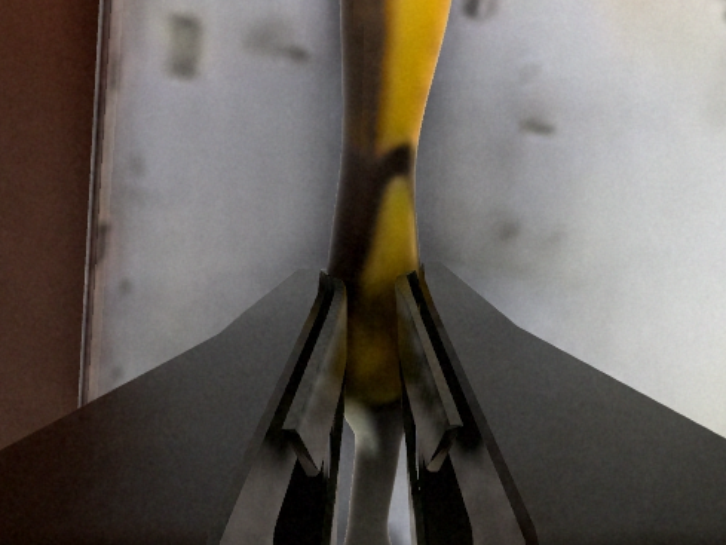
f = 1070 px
Range to the surface at (x=553, y=426) (centimetres)?
Answer:
7.3 cm.
In this image, which is closer: the surface at (x=677, y=201) or the surface at (x=358, y=131)?
Answer:
The surface at (x=358, y=131).
Range to the surface at (x=97, y=434) (centimetres)?
Answer:
7.3 cm.
Camera distance of the surface at (x=685, y=20) (centimetres)?
Answer:
12.2 cm.
Give me the depth of the surface at (x=627, y=25). Answer in centimetres.
Answer:
12.2 cm.
